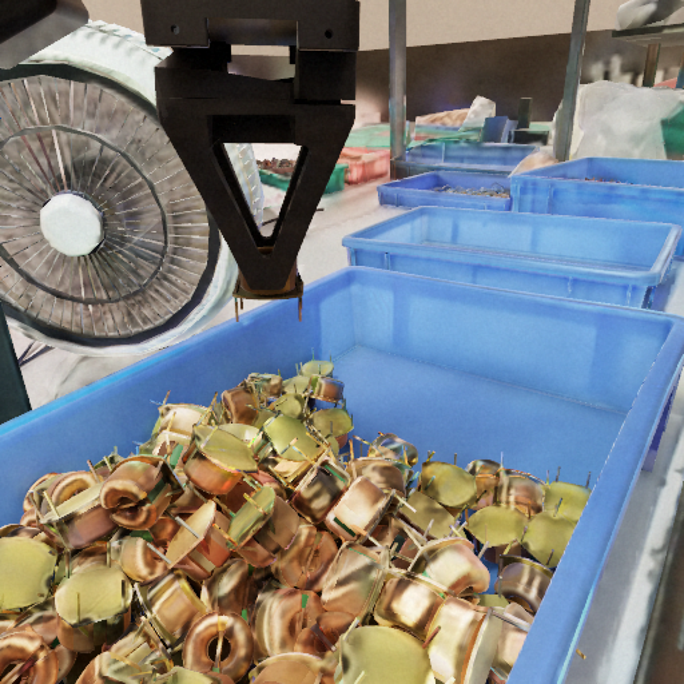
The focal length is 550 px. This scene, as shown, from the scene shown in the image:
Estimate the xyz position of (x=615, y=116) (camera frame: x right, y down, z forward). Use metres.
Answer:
(0.648, -0.534, 1.306)

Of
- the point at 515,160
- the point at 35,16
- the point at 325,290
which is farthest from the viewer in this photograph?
the point at 515,160

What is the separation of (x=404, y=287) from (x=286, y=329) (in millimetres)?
115

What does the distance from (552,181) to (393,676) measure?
32.45 inches

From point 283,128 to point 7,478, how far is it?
236 millimetres

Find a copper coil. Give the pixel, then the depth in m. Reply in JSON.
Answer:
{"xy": [257, 540], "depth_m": 0.212}

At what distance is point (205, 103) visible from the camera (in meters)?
0.18

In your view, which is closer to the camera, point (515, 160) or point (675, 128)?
point (675, 128)

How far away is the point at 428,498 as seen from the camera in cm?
27.7

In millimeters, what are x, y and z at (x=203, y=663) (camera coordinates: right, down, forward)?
(-51, 118, 203)

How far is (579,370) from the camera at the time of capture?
0.42 metres

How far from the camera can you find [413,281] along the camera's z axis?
48.5 cm

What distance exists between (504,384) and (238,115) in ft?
1.11

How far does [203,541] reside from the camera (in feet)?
0.71

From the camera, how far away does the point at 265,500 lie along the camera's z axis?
8.76 inches

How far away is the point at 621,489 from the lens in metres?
0.23

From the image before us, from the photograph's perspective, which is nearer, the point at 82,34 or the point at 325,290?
the point at 82,34

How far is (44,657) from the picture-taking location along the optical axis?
18.9 cm
